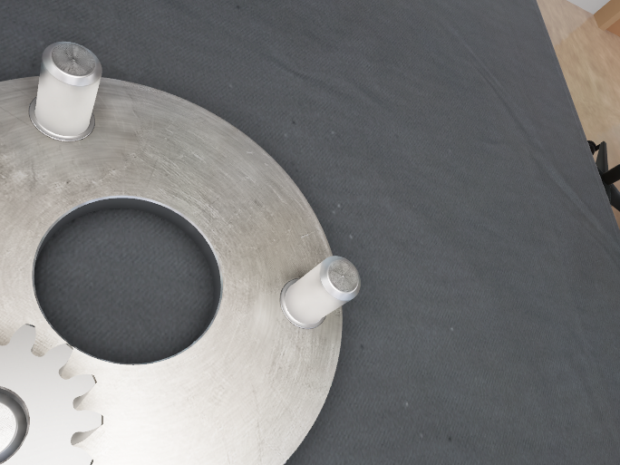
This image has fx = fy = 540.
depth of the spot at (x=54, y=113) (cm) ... 15.5
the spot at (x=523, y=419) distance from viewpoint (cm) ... 21.3
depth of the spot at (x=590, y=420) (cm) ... 23.2
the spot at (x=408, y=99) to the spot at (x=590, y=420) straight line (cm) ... 17.3
